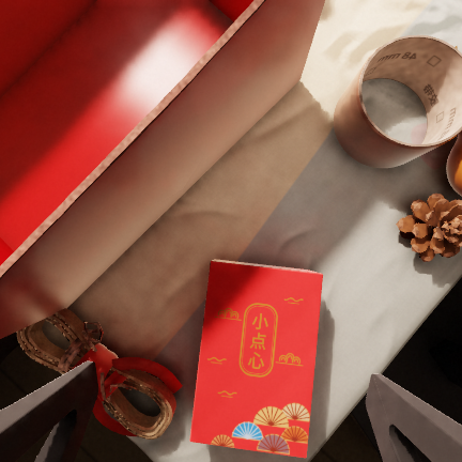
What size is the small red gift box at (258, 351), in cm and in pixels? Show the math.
Physical size ≈ 12.1 cm
Edges: (247, 450), (269, 265)
Apparent size = √((269 − 247)² + (450 − 265)²) = 186 px
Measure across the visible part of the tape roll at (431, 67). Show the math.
Physical size ≈ 7.8 cm
Edges: (377, 49), (428, 151)
Apparent size = √((428 − 377)² + (151 − 49)²) = 114 px
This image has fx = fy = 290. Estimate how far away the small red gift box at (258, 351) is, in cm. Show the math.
Depth = focal length × physical size / apparent size = 290 × 12.1 / 186 = 18.9 cm
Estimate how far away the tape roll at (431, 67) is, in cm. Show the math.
Depth = focal length × physical size / apparent size = 290 × 7.8 / 114 = 19.8 cm
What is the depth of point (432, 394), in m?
0.682
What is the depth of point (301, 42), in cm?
19.0
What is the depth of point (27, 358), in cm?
95.9
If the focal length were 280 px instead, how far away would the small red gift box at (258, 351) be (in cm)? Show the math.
Depth = focal length × physical size / apparent size = 280 × 12.1 / 186 = 18.2 cm
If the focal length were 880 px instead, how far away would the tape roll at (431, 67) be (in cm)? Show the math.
Depth = focal length × physical size / apparent size = 880 × 7.8 / 114 = 60.2 cm
